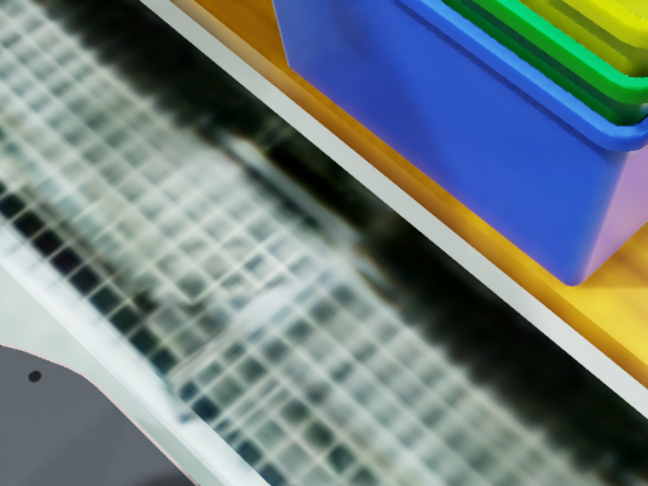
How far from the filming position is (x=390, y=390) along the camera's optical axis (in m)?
1.476

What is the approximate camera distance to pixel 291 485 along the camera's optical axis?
1425 mm

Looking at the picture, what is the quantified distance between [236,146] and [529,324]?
1.292ft

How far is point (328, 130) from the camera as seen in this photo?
712 mm

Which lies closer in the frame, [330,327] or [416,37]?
[416,37]

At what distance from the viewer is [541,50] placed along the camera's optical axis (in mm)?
517

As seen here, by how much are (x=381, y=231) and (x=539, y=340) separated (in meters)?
0.212

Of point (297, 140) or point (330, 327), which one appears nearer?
point (330, 327)

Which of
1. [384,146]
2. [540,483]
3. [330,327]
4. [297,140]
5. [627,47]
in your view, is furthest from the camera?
[297,140]

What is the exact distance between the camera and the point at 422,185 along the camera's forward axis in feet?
2.195

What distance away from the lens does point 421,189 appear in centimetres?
67.3

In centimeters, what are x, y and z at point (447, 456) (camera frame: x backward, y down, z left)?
(-143.6, 21.3, -12.3)

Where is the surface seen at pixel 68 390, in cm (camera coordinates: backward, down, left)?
(-134.4, 13.7, 23.9)

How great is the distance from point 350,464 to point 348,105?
807 mm

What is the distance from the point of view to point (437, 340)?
1505 millimetres

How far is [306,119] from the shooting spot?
725 millimetres

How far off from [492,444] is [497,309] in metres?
0.156
